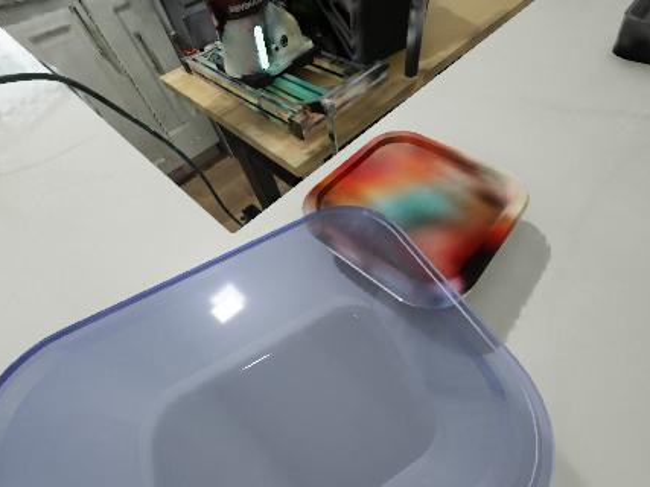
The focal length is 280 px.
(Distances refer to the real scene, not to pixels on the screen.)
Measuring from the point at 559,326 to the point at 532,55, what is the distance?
316 millimetres

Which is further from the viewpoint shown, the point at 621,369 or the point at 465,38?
the point at 465,38

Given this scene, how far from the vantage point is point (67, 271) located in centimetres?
20.8

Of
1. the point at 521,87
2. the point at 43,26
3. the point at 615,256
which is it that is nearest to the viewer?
the point at 615,256

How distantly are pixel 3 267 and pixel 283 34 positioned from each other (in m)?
0.665

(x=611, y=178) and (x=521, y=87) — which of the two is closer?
(x=611, y=178)

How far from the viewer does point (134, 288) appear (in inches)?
7.59

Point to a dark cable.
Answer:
(15,76)

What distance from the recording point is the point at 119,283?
0.644 ft

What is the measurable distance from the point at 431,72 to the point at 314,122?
1.132ft

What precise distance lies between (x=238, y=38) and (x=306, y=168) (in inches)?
12.58

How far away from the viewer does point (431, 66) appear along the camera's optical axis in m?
0.667

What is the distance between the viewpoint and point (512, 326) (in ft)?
0.485

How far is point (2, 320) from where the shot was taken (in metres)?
0.192

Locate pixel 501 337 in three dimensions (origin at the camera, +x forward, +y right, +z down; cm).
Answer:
(14.6, 9.4, 4.9)

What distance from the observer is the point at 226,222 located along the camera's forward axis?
4.792 feet

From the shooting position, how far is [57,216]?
24.3cm

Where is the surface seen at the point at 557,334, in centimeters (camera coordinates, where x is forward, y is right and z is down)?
(14.3, 12.3, 4.7)
